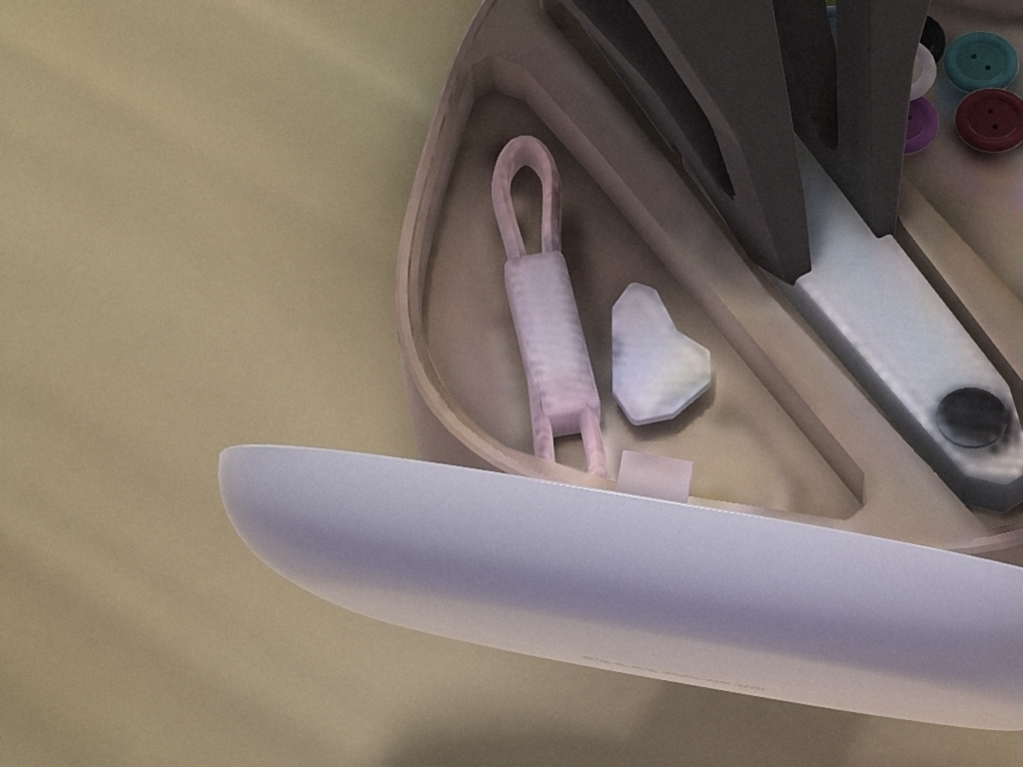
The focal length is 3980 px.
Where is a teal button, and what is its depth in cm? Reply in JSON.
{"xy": [992, 52], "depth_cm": 60.6}
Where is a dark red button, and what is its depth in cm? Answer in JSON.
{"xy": [988, 112], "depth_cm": 60.1}
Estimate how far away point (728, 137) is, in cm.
55.7
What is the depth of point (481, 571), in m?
0.451
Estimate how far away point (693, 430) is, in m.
0.572
